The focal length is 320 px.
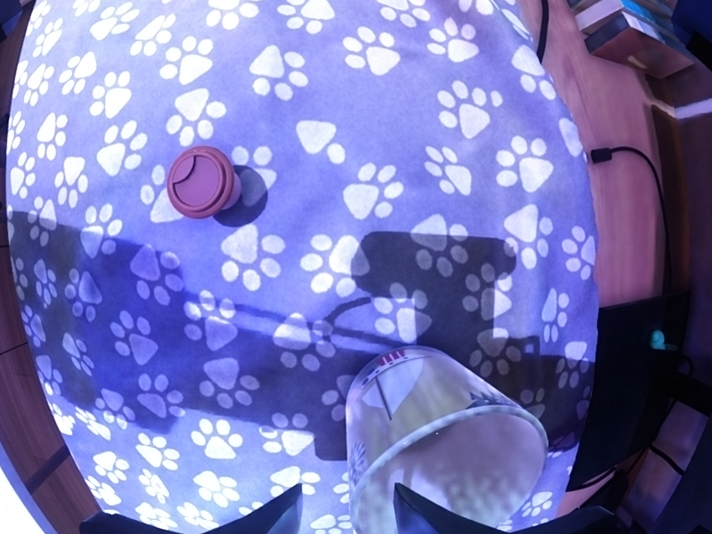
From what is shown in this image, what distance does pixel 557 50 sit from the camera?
0.595 feet

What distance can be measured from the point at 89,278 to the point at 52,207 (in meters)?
0.060

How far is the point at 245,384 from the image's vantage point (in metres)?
0.172

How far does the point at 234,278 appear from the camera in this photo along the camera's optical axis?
0.168 meters

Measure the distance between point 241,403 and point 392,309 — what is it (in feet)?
0.354

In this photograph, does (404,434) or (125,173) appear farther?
(125,173)

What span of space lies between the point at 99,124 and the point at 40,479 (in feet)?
3.517

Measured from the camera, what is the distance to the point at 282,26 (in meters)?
0.150

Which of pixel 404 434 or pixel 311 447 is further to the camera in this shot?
pixel 311 447

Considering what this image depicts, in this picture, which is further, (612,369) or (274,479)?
(612,369)

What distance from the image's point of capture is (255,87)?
0.156 meters

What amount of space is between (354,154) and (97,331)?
196 millimetres

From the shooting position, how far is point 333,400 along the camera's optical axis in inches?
7.23

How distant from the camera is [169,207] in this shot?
0.521ft

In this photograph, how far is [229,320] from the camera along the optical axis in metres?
0.170

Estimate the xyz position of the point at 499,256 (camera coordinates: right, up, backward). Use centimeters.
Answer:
(8.8, 0.6, -18.4)

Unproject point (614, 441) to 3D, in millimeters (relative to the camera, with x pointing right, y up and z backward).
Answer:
(273, -178, -225)

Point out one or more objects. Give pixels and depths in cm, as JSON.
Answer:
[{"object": "black cable", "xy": [545, 12], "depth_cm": 17.1}, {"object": "small brown toy cup", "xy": [199, 190], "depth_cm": 12.6}]
